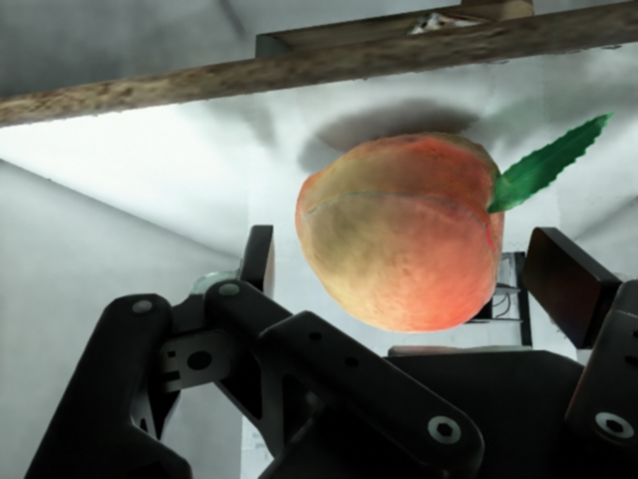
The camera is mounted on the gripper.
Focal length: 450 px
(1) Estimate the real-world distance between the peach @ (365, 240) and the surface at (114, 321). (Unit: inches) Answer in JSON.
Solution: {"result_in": 2.9}
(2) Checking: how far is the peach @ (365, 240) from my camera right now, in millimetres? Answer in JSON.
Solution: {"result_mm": 139}
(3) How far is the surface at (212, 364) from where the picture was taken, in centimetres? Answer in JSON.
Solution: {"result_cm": 10.4}
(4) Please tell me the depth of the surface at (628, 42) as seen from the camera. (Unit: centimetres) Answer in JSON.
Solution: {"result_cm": 11.8}
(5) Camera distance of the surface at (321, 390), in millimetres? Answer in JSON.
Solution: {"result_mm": 75}
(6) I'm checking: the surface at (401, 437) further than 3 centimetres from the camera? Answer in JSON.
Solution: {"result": true}
